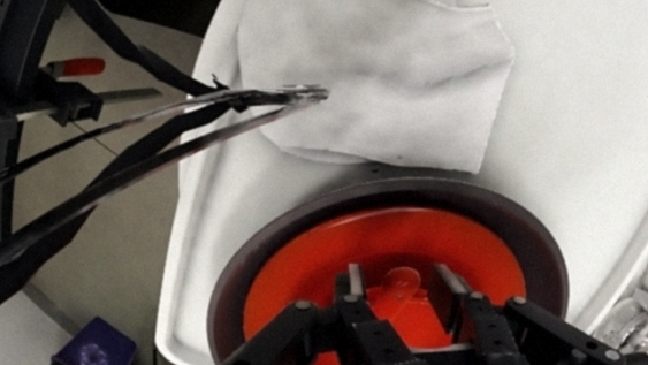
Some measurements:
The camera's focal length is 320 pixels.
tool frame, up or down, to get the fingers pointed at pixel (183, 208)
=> up
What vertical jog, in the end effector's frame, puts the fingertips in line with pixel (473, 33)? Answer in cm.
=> up 13.6
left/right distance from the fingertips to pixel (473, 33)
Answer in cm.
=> right 4.5
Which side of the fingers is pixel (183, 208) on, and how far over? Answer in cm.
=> left 14.7
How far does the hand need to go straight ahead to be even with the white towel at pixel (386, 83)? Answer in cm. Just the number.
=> 6.0
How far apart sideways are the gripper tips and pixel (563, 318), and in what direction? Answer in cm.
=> right 16.5
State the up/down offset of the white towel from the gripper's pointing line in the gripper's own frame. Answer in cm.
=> up 11.2
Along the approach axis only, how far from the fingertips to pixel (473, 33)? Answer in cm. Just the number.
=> 1.0
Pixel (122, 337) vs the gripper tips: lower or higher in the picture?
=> lower
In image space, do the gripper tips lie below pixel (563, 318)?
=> no
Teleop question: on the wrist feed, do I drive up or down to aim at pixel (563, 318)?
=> down
